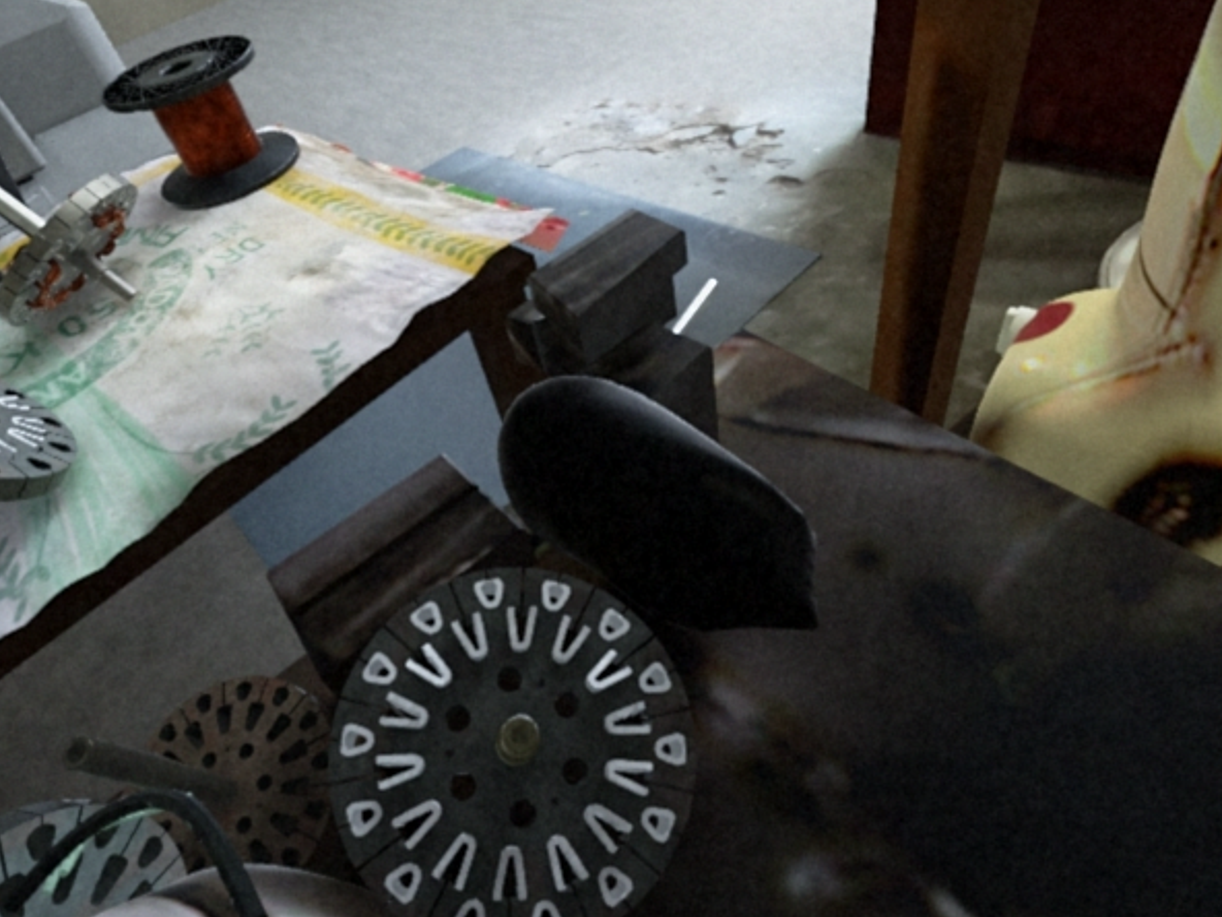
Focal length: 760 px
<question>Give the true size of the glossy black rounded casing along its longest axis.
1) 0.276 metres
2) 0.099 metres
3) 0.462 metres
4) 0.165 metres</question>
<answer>4) 0.165 metres</answer>
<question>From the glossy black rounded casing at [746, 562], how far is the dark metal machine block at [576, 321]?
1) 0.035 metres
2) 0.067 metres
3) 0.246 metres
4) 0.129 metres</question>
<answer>4) 0.129 metres</answer>
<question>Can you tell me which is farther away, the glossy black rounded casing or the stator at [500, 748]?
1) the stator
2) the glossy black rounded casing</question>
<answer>2) the glossy black rounded casing</answer>
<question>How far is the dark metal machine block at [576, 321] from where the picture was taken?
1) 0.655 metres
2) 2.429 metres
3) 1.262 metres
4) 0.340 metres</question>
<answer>4) 0.340 metres</answer>
